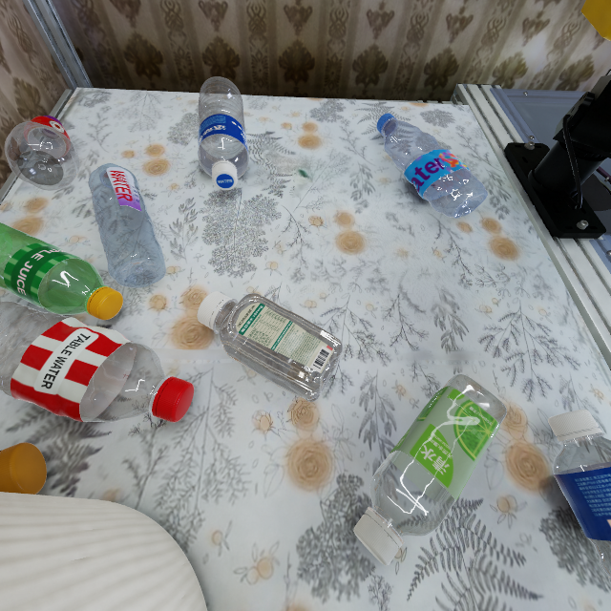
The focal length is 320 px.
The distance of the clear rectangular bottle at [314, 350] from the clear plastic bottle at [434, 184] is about 29.6 cm.
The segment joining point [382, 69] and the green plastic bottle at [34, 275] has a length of 66.5 cm.
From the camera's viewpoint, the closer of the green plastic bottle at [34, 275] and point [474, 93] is the green plastic bottle at [34, 275].
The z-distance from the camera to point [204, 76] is 60.9 cm.
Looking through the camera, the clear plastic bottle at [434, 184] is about 41.8 cm away.
